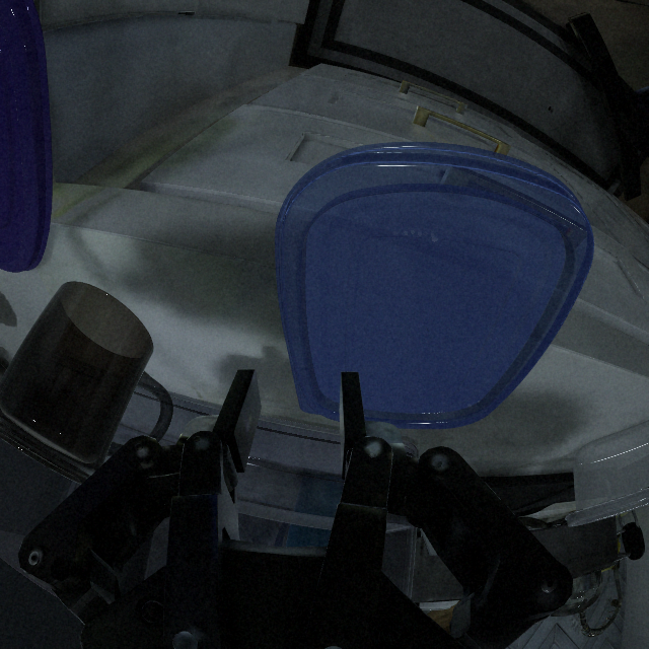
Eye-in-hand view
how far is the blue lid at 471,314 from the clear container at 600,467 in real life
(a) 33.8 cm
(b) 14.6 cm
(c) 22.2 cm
(c) 22.2 cm
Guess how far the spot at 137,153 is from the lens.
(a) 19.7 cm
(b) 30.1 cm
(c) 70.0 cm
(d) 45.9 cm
(a) 19.7 cm
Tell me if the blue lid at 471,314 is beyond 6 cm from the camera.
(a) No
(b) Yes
(b) Yes
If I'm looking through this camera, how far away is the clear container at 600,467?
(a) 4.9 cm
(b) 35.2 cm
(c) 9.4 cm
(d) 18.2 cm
(d) 18.2 cm
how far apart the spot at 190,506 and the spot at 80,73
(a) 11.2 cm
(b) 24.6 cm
(b) 24.6 cm
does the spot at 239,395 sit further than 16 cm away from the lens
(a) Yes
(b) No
(b) No
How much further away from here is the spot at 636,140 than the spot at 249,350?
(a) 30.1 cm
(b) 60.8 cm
(a) 30.1 cm
